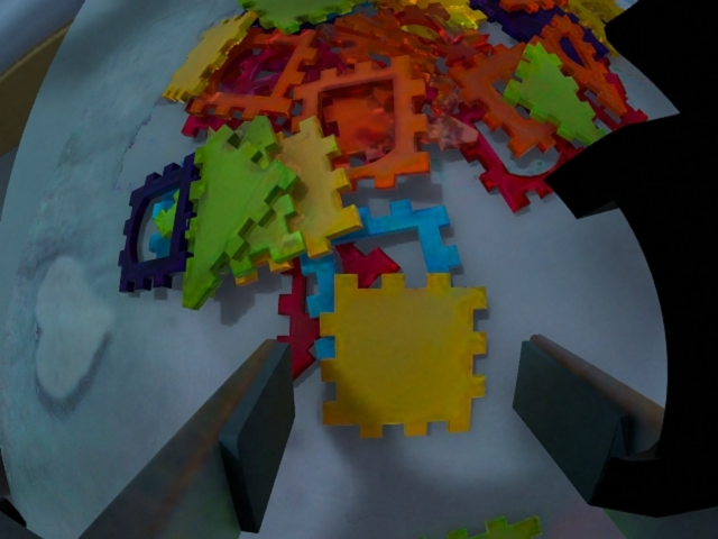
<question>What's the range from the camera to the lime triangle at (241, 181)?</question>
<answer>108mm</answer>
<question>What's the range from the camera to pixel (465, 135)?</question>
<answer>120mm</answer>
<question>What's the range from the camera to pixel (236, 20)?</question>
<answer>128mm</answer>
